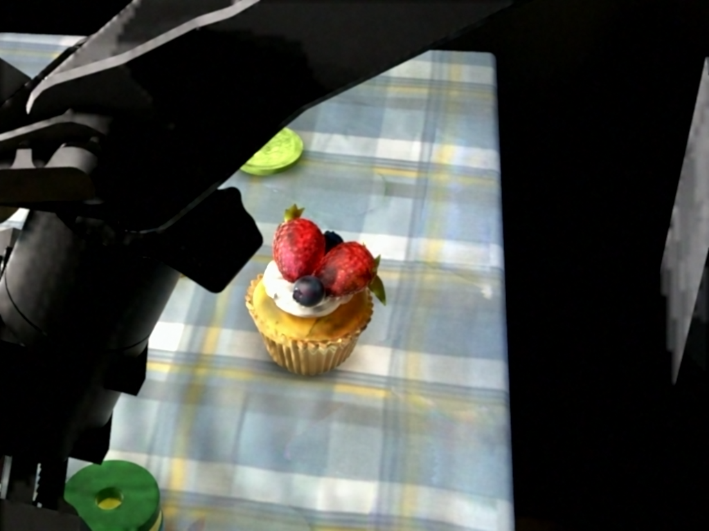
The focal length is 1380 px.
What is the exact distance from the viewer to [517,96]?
1.389 meters

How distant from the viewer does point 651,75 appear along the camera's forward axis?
1.371 metres

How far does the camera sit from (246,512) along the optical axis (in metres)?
0.639

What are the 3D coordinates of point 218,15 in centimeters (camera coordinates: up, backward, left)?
(6.8, -37.4, 3.7)

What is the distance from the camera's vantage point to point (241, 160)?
393 mm

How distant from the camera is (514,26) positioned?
1.336 m

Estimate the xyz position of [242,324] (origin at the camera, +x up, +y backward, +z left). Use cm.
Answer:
(-3.1, -73.2, 5.9)

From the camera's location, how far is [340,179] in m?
0.825

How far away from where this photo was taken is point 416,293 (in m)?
0.751

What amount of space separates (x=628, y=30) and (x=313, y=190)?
0.612 metres

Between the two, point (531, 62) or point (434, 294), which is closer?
point (434, 294)

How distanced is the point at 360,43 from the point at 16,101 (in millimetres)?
138

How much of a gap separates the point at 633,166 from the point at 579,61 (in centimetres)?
15.5

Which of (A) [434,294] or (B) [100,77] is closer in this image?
(B) [100,77]

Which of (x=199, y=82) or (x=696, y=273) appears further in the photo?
(x=696, y=273)

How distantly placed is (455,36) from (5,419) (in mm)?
246

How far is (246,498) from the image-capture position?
646 mm
